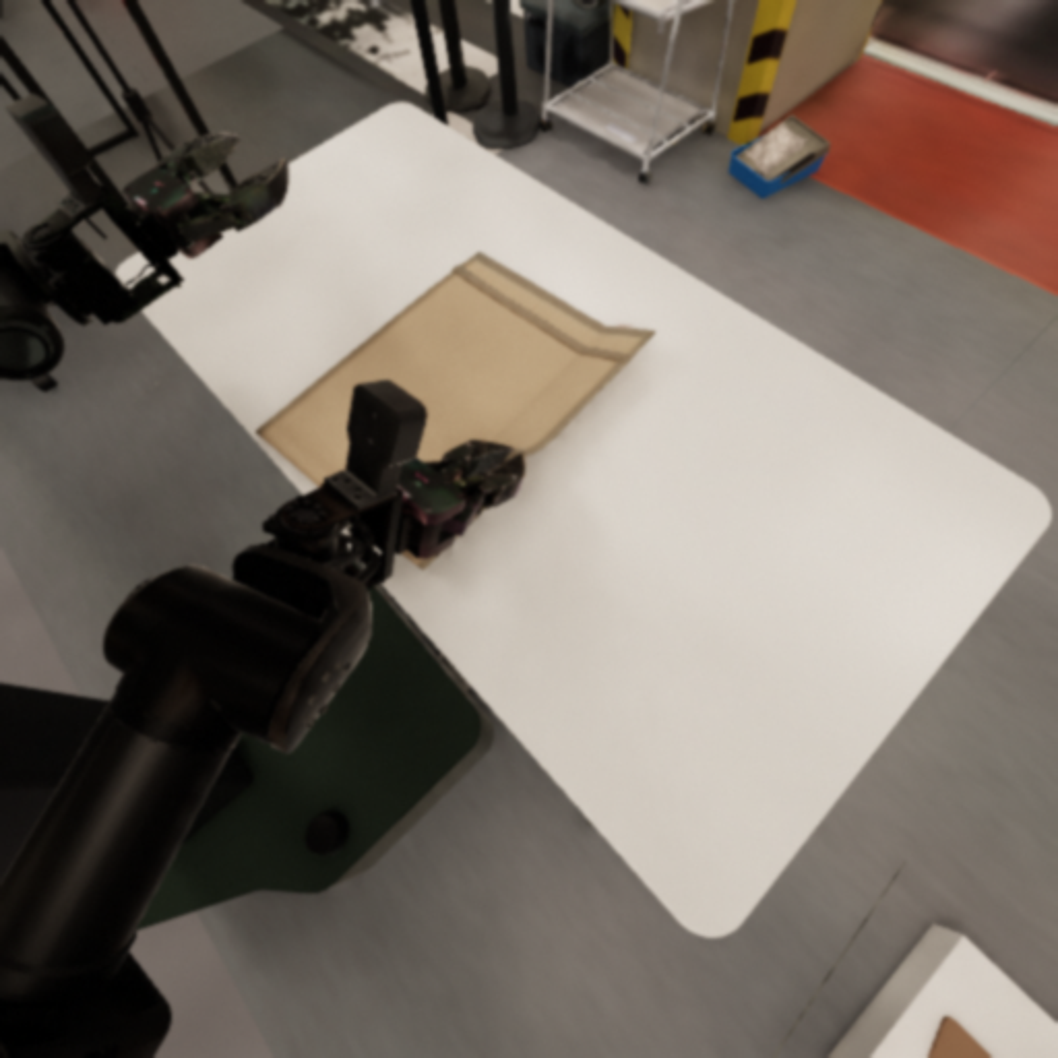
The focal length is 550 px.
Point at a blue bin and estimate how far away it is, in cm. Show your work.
Location: (761, 178)
Opposite edges: (766, 134), (795, 183)
Size in pixels = √((795 − 766)² + (183 − 134)²) = 57 px
Real size ≈ 19.8 cm
Distance from the camera = focal length × real size / size in pixels = 550 × 19.8 / 57 = 191.1 cm
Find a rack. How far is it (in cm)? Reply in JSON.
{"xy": [656, 118], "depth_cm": 189.3}
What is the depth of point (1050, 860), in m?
1.111
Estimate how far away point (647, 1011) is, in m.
1.053
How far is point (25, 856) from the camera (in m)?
0.290
